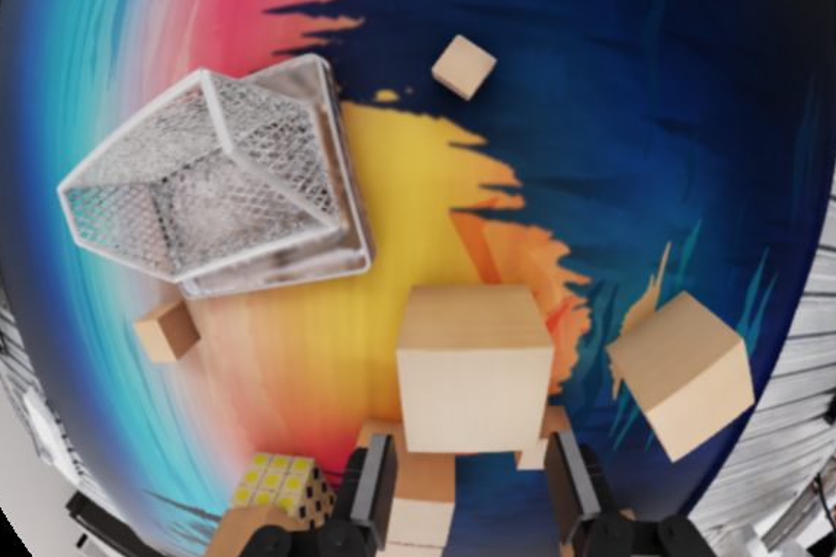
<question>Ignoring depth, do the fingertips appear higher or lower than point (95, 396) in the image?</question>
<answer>In the image, the fingertips appear lower than point (95, 396).</answer>
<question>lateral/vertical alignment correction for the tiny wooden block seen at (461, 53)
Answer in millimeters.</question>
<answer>Slide 3 mm to the left and 139 mm up.</answer>
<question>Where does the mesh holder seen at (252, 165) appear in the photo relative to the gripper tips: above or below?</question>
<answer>In the photo, the mesh holder seen at (252, 165) is above the gripper tips.</answer>
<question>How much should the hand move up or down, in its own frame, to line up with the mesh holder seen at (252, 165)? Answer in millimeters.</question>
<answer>For the arm to point straight at the mesh holder seen at (252, 165), its up/down shift in the gripper's own frame is 99 mm up.</answer>
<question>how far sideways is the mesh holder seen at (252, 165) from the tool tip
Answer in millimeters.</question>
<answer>About 65 mm to the left.</answer>
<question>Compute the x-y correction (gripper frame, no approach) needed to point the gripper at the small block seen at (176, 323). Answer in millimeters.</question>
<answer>Needs 180 mm to the left and 4 mm up to point at the small block seen at (176, 323).</answer>
